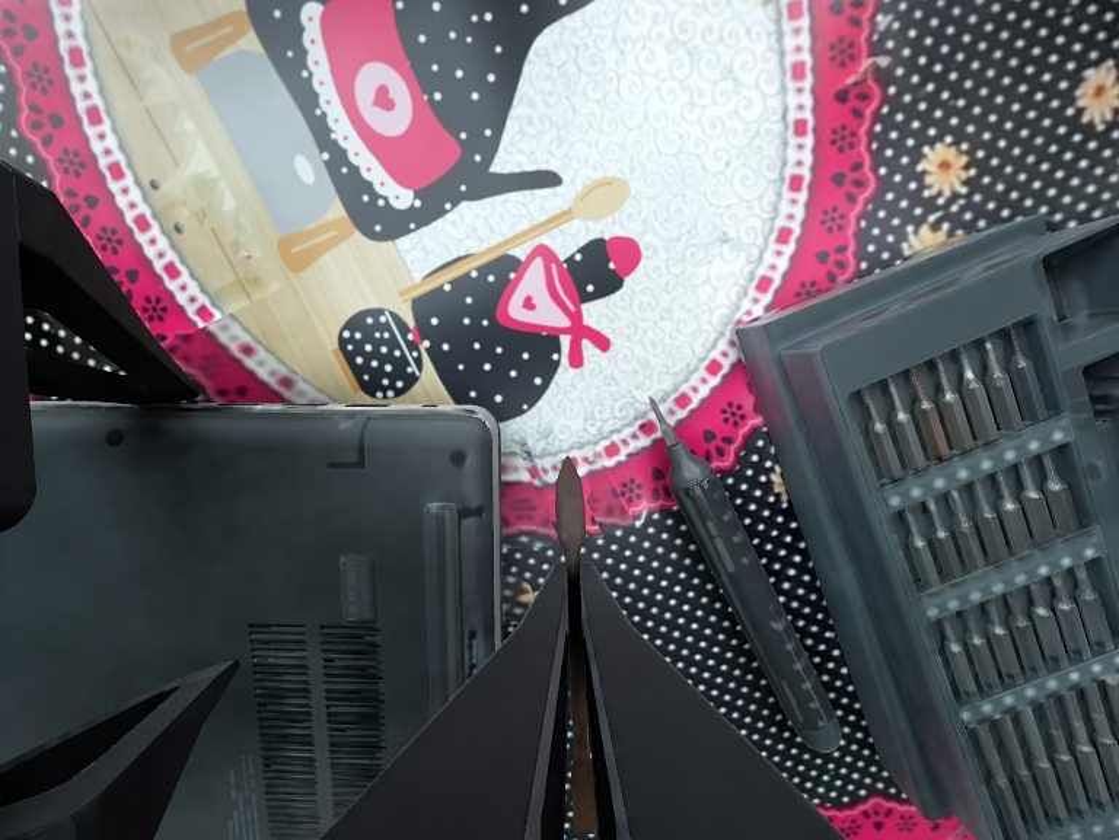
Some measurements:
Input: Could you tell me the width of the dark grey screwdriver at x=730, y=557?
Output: About 16 millimeters.
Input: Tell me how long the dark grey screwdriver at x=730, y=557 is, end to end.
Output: Approximately 133 millimeters.
